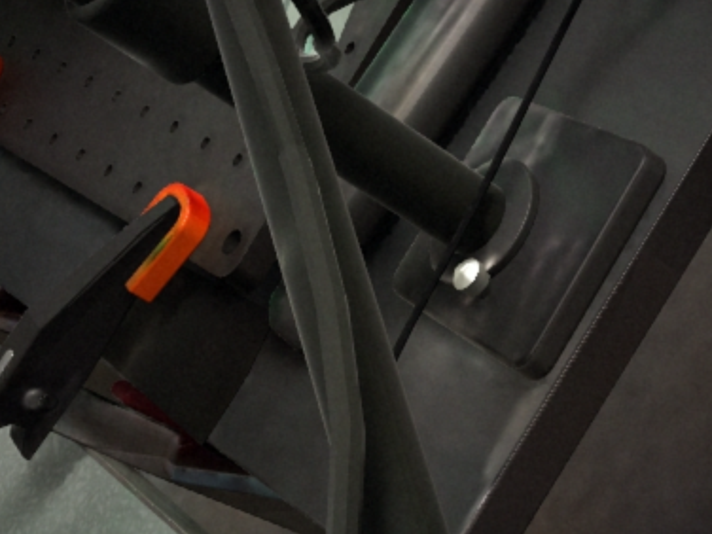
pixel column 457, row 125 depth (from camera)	94.7 cm
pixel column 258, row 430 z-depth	94.9 cm
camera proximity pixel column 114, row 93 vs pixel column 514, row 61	pixel column 514, row 61
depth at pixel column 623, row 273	85.0 cm
